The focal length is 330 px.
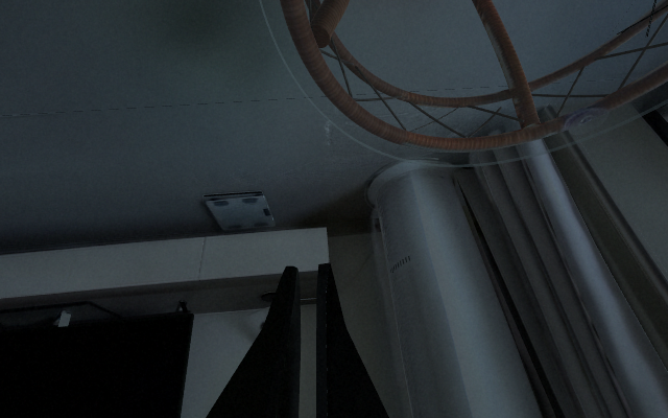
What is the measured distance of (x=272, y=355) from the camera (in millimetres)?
97

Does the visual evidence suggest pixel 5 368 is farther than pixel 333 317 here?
Yes

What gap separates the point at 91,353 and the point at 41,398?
0.579ft

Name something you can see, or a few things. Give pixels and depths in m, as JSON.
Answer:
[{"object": "flat rectangular panel", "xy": [231, 213], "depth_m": 1.461}]

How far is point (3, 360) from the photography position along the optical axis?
3.751 feet

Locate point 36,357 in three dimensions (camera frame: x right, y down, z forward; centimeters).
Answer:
(-104.1, 52.0, 114.6)

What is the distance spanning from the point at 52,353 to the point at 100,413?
29.7cm

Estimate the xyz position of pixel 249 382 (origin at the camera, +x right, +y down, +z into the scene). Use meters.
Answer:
(-0.023, 0.048, 0.091)

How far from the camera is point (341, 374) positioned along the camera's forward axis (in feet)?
0.303

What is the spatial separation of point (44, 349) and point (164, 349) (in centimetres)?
42.7

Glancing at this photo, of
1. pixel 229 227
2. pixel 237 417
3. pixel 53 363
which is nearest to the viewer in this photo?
pixel 237 417

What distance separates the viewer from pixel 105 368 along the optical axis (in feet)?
3.695

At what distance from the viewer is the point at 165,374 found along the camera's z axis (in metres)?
1.114

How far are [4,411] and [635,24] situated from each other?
1.755 meters

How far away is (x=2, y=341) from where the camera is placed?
1.177 metres

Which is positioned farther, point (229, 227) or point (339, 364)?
point (229, 227)

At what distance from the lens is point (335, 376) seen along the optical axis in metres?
0.092

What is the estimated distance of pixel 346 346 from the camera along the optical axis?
99mm
